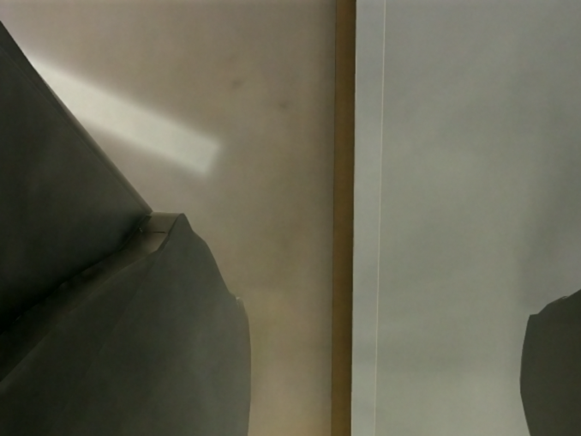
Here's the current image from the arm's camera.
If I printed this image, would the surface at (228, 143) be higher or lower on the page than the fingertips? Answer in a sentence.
The surface at (228, 143) is higher in the image.

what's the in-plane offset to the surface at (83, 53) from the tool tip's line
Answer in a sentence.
The move is 0.036m to the left and 0.023m up.

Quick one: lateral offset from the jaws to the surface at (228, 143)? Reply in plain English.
0.020m to the left to line up with the surface at (228, 143).

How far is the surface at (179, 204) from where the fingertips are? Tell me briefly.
0.031m in a straight line.

